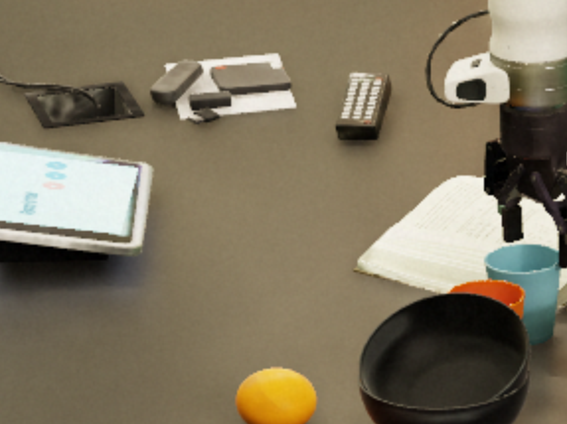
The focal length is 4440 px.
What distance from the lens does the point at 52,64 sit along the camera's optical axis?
5.29 metres

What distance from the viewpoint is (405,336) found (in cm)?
427.8

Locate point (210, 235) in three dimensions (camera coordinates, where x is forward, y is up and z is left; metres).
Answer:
(4.745, -0.025, 0.078)

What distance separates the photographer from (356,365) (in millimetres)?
4398

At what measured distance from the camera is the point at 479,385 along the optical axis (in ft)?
13.93

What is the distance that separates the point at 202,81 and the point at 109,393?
35.15 inches

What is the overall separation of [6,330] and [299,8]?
3.323 ft

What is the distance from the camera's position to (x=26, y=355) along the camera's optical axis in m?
4.47

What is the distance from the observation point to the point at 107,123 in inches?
200.31

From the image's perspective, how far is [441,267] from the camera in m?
4.57

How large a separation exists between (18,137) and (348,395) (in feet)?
2.82

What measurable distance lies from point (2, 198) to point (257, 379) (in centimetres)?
58.3

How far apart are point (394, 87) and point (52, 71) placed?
419 mm

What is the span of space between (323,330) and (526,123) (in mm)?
324

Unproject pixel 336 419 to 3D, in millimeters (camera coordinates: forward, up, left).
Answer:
(4280, -200, -51)

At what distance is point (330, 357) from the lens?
442.0cm

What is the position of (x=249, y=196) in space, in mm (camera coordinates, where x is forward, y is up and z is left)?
(4847, 17, 37)

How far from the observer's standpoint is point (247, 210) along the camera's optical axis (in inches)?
189.34
